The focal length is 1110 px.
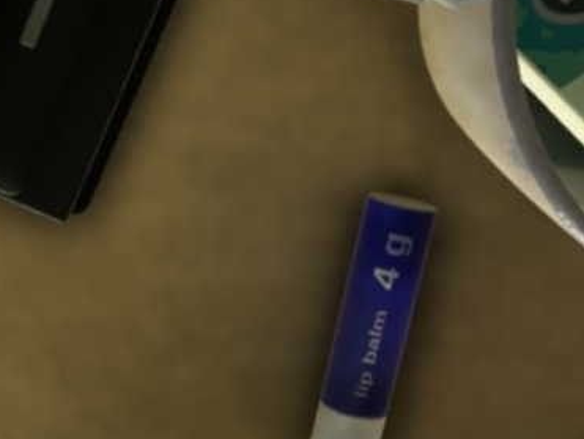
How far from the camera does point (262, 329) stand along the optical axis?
0.28m

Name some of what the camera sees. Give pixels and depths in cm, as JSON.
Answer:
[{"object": "blue lip balm tube", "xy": [405, 239], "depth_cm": 25.7}]

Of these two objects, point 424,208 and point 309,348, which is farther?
point 309,348

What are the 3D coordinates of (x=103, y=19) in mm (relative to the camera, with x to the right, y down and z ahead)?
(-42, -45, 254)

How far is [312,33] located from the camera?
26.6cm

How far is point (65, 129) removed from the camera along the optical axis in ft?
0.85

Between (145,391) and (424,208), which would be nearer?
(424,208)

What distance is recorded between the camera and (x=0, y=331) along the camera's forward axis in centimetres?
27.8

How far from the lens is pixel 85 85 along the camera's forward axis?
0.841 feet

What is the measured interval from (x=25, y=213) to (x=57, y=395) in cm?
4.7

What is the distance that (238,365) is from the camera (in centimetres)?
28.0

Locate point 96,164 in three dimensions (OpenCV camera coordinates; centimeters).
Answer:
(-4.6, -1.3, 26.5)

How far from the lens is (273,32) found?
265mm

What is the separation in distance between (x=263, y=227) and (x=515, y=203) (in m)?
0.06

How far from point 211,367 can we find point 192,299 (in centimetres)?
1.8

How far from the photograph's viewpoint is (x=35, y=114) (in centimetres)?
25.5

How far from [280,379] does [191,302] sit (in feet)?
0.10
